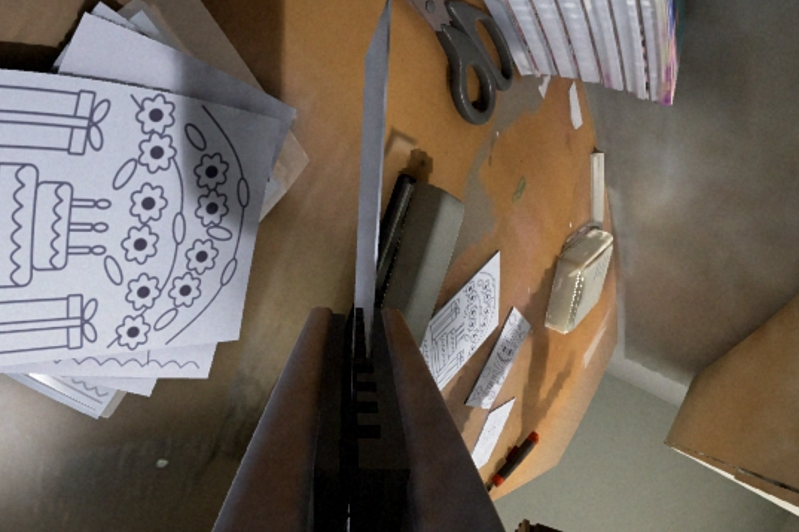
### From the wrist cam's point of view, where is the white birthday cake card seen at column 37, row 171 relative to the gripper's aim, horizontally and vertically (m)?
left 0.094, up 0.041

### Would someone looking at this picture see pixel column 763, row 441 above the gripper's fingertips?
no

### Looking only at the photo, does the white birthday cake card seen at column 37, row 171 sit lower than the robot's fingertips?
no

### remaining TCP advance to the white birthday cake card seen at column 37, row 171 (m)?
0.045

